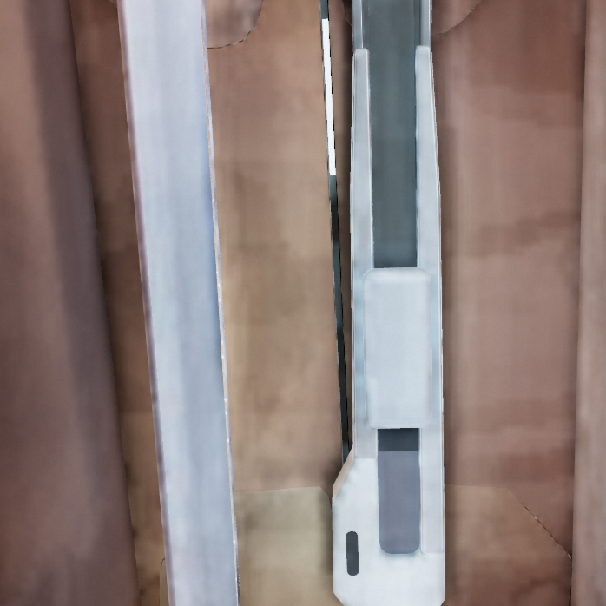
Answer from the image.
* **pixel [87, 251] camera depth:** 0.185 metres
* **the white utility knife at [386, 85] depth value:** 0.172 metres
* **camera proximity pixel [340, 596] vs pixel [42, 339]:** pixel [42, 339]
